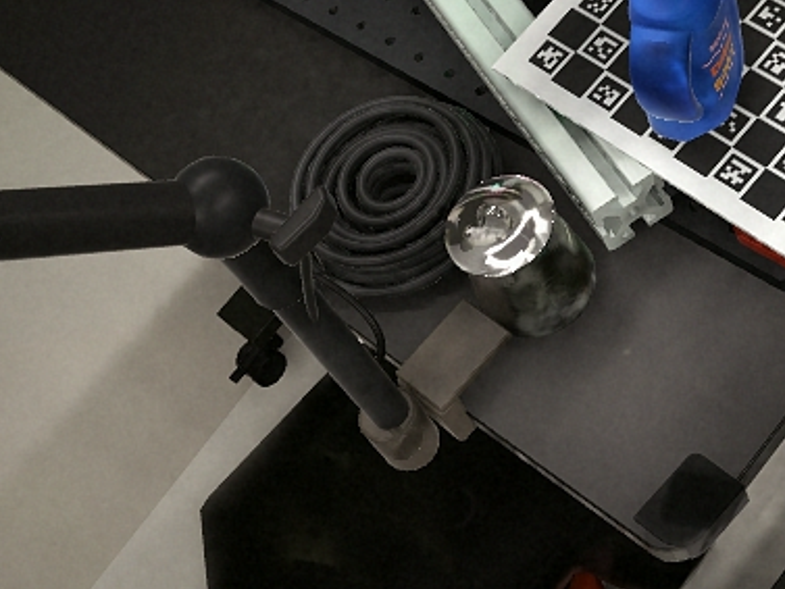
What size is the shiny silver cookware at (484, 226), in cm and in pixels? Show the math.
Actual span ≈ 5.5 cm
Edges: (445, 226), (553, 226)
Span in the image = 553 - 445 = 108 px
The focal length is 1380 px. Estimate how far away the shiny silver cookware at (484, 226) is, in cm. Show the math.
Depth = focal length × actual span / span in the image = 1380 × 5.5 / 108 = 70.3 cm
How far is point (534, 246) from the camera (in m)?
0.656
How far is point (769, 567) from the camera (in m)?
1.404
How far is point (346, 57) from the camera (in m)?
0.850
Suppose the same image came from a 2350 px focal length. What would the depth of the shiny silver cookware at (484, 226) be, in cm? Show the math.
Depth = focal length × actual span / span in the image = 2350 × 5.5 / 108 = 119.7 cm
